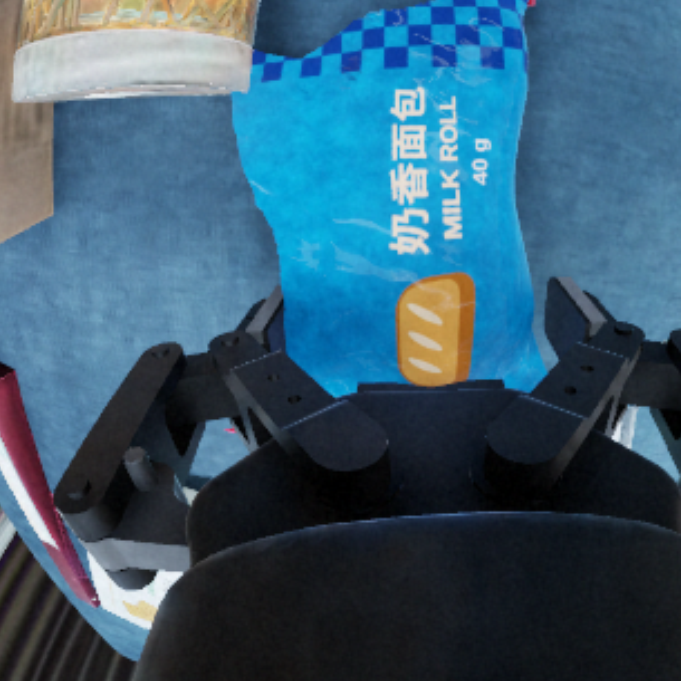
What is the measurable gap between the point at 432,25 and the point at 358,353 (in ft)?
0.321

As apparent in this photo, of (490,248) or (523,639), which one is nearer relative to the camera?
(523,639)

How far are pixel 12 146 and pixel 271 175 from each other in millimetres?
137

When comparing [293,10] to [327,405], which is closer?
[327,405]

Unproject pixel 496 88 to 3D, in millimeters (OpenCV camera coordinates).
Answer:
(41, -70, 103)

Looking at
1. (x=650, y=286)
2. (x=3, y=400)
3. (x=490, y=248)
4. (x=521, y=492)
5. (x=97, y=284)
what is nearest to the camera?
(x=521, y=492)

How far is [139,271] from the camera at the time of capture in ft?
0.642

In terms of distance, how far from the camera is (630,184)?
0.145 m

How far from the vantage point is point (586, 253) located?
0.163 m

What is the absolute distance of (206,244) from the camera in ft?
0.606

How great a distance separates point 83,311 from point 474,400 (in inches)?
8.27

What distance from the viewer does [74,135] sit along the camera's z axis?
168 millimetres

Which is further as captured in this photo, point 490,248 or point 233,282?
point 233,282

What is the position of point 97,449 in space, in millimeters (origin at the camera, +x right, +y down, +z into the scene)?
(-49, 22, 78)

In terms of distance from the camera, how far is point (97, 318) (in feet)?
0.697

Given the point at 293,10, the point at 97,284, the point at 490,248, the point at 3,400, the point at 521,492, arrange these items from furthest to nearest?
the point at 3,400
the point at 97,284
the point at 293,10
the point at 490,248
the point at 521,492

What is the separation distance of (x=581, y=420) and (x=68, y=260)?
232mm

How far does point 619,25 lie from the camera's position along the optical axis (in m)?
0.115

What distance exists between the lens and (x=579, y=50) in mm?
124

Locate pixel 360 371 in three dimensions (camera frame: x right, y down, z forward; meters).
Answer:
(0.006, 0.009, 0.127)

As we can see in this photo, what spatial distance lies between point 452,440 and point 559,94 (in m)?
0.140

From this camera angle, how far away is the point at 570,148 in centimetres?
14.4

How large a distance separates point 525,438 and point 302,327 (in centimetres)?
8.0
